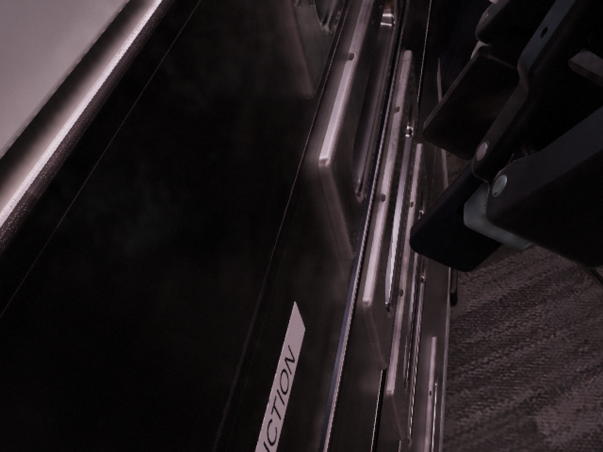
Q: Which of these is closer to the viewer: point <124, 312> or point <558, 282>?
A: point <124, 312>
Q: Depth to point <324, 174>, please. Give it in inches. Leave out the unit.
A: 8.0
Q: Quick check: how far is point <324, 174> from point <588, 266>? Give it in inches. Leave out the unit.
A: 3.7
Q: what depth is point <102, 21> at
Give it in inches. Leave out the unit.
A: 3.5
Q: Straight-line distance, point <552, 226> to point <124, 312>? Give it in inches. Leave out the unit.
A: 3.3
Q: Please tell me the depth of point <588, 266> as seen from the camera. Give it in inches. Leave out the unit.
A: 5.2
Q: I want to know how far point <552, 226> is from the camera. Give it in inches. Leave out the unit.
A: 4.9
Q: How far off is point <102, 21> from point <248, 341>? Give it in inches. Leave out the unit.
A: 3.2
